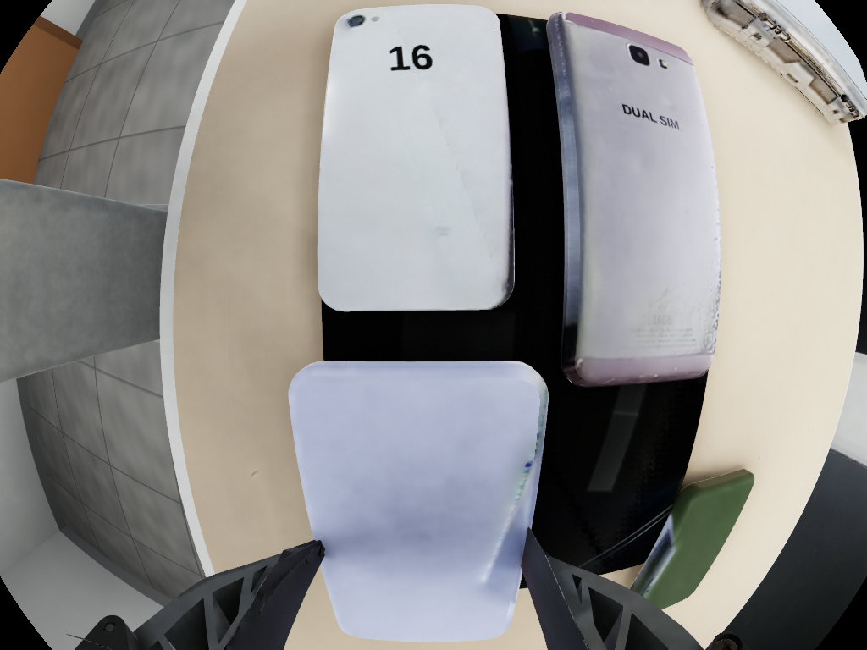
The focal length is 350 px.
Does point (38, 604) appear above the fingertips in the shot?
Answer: No.
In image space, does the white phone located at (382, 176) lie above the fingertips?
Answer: Yes.
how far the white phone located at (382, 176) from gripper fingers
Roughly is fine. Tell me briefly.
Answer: About 4 inches.
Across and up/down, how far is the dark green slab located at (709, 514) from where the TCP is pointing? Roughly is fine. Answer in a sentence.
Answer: Move 5 inches right and 1 inch down to align with the dark green slab located at (709, 514).
